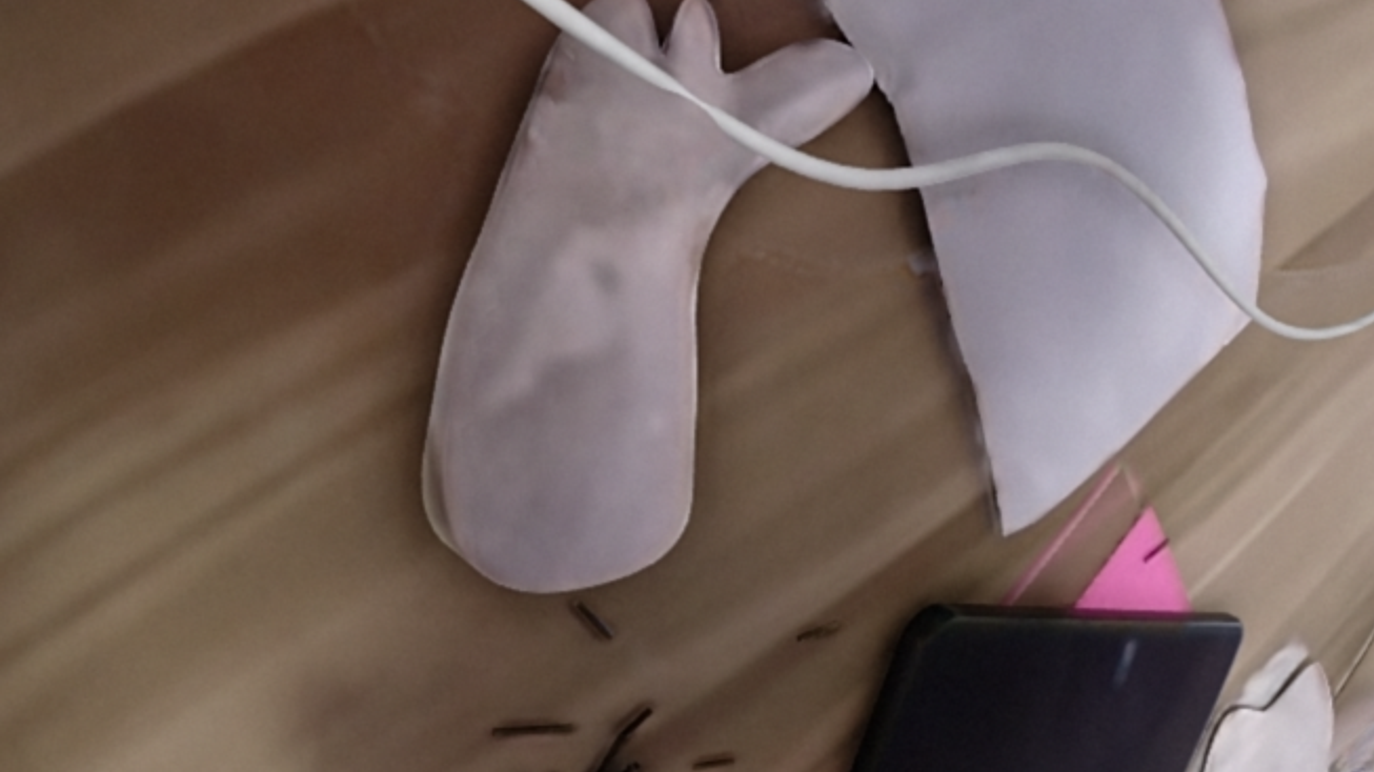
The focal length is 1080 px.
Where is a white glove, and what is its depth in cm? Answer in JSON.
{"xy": [558, 461], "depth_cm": 14.7}
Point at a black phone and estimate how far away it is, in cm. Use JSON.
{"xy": [985, 737], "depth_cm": 25.3}
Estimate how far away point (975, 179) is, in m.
0.190
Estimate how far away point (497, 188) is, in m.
0.146
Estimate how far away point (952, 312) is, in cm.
20.0
